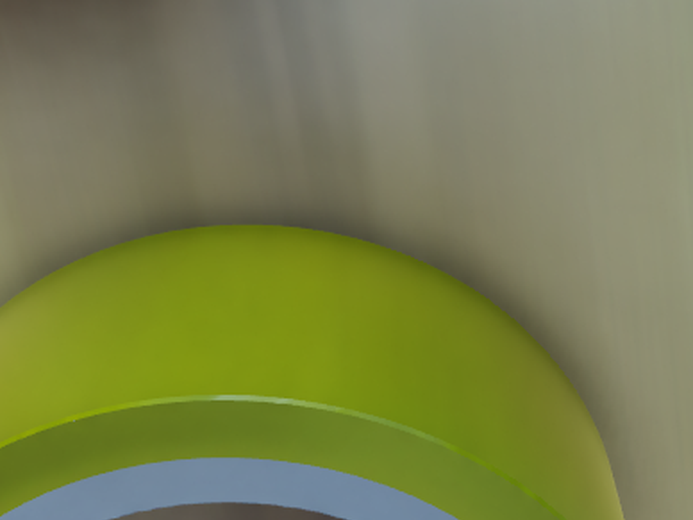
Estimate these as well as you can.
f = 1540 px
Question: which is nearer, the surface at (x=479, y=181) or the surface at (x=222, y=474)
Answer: The surface at (x=222, y=474)

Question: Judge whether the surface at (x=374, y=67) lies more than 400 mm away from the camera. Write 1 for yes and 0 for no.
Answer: 0

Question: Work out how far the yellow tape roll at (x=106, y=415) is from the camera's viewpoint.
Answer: 161 mm

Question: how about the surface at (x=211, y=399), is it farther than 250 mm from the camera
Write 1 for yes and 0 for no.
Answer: 0

